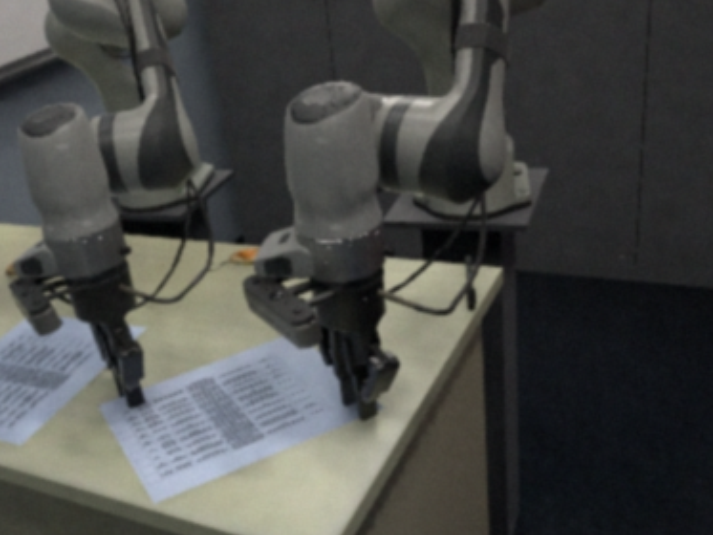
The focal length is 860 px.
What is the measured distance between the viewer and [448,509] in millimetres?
1216

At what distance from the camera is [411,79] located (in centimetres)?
270.4

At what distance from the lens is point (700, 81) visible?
7.906 feet

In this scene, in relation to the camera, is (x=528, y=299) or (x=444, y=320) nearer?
(x=444, y=320)

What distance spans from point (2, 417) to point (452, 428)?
0.596 meters

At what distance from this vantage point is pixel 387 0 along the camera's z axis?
49.71 inches

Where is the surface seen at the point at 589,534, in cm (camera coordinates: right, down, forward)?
(46.0, 53.8, 180.0)

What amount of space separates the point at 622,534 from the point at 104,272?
1.293 meters

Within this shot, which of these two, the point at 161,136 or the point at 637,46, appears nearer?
the point at 161,136

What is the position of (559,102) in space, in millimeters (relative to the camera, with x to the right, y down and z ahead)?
(562, -467, 2569)

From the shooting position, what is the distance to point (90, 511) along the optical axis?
100.5 centimetres

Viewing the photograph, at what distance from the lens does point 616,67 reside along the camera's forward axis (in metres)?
2.471

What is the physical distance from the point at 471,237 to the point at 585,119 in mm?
1247

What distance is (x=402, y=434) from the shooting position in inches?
36.71

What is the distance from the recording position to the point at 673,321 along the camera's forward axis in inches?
98.32

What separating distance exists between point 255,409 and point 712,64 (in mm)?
1852

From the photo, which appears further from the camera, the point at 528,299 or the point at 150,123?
the point at 528,299
